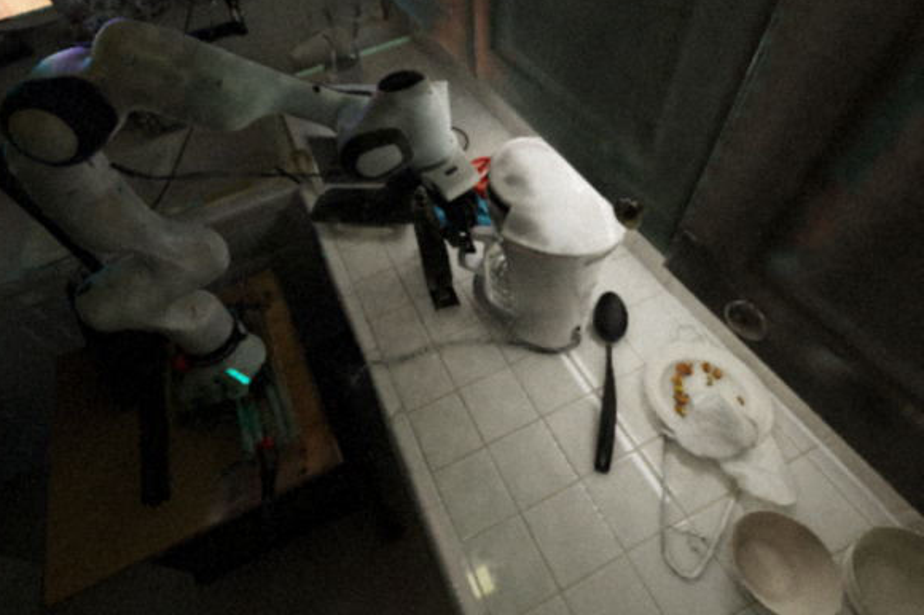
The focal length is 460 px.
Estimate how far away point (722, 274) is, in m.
0.36
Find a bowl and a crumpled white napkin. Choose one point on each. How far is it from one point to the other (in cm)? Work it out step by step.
Bowl: pixel (795, 591), depth ≈ 62.0 cm
Crumpled white napkin: pixel (704, 430), depth ≈ 71.8 cm
Gap in the image plane ≈ 18.7 cm
Depth gap = 71.8 − 62.0 = 9.8 cm
Straight-line distance = √(gap in the image plane² + depth gap²) = √(18.7² + 9.8²) = 21.1 cm
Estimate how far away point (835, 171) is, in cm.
26.0
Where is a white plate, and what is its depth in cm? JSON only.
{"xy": [749, 389], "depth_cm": 77.6}
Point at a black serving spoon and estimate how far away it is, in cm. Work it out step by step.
Pixel: (604, 435)
Edge pixels: (602, 472), (613, 365)
Apparent span = √((613 − 602)² + (472 − 365)²) = 108 px
Physical span ≈ 18.0 cm
Depth = focal length × physical span / apparent span = 460 × 18.0 / 108 = 76.7 cm
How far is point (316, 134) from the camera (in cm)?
113.2
